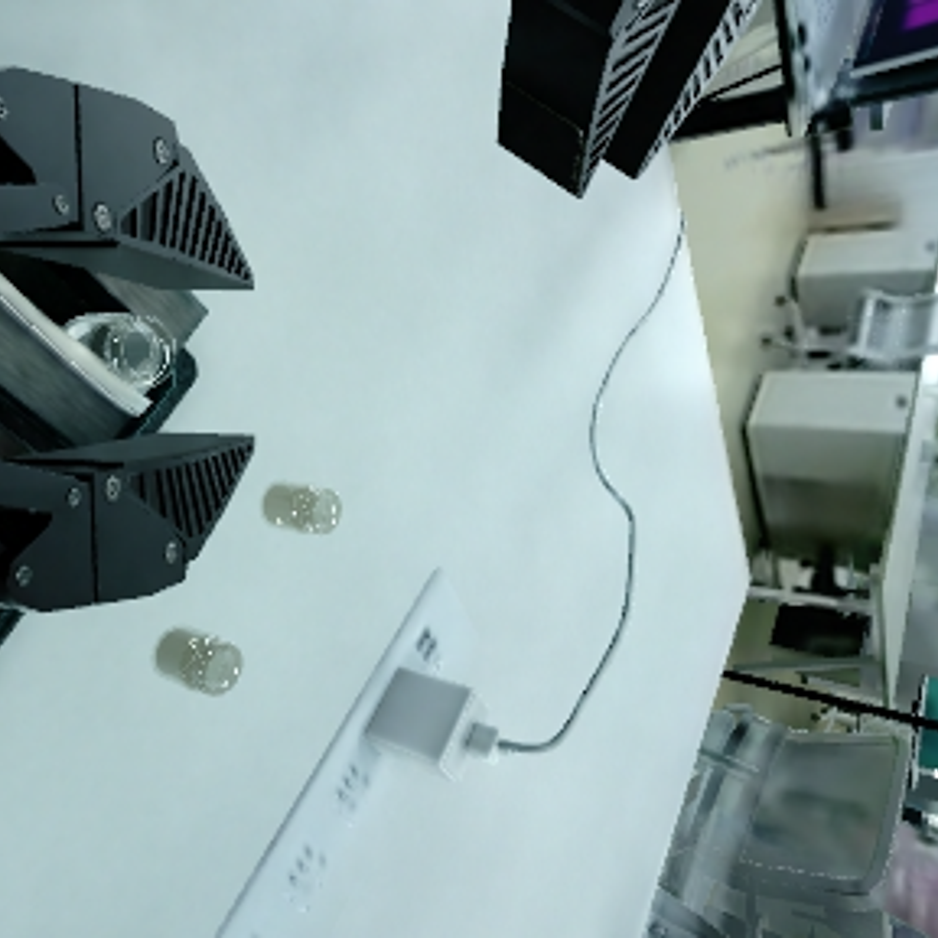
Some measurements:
up or down, tool frame, gripper line to the white charger cable near x=483, y=737, how far
Down 17.7 centimetres
how much left or right till im lined up with the white power adapter near x=438, y=711
Right 4.5 centimetres
aim check on the surface at x=317, y=324, tolerance 5.1 centimetres
Yes or no?
Yes
